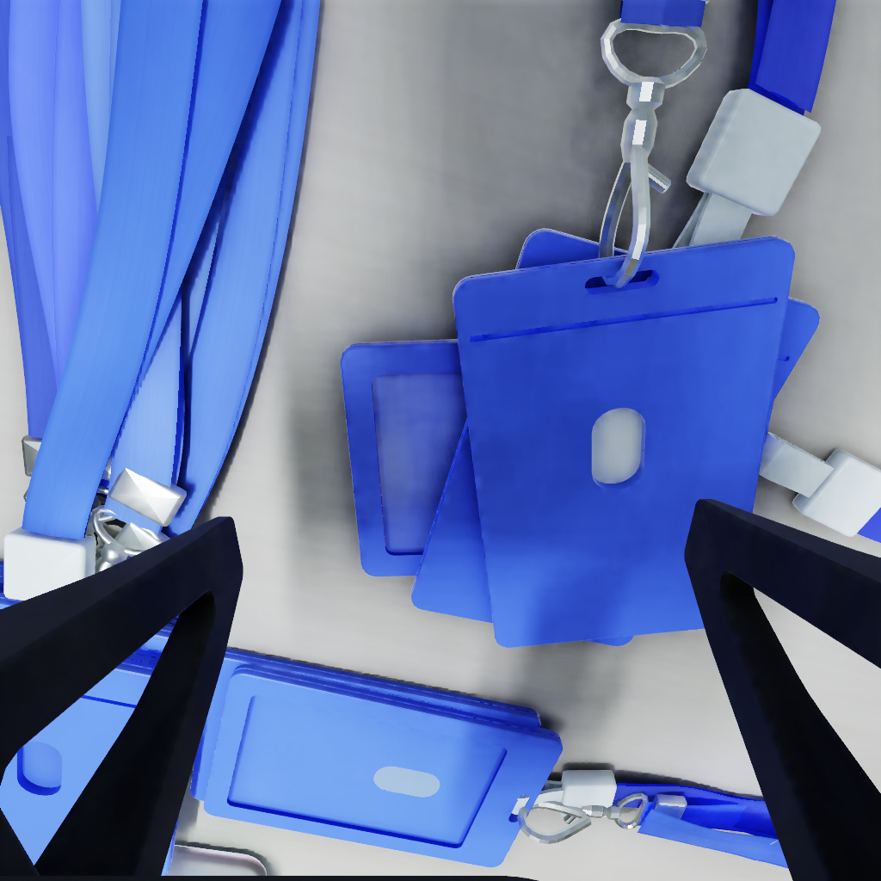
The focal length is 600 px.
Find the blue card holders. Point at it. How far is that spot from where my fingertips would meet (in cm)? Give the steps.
Where the fingertips would meet: at (464, 535), depth ≈ 11.6 cm
Blue card holders: at (615, 428), depth ≈ 14.3 cm
Forward = object depth - fingertip depth = 14.3 - 11.6 = 2.7 cm
Right of the fingertips ≈ 3.7 cm
Down from the fingertips ≈ -2.1 cm
Total distance = √(forward² + right² + down²) = √(2.7² + 3.7² + (-2.1)²) = 5.0 cm
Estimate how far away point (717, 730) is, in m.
0.21
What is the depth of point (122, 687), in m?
0.16
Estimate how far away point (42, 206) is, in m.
0.13
